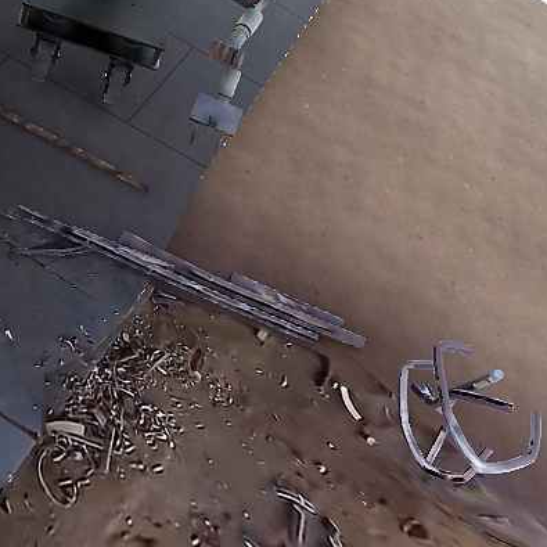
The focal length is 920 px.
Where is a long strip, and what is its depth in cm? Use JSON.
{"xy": [86, 241], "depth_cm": 287.2}
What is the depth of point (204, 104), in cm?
279.0
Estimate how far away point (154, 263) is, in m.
2.95
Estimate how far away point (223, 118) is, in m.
2.80
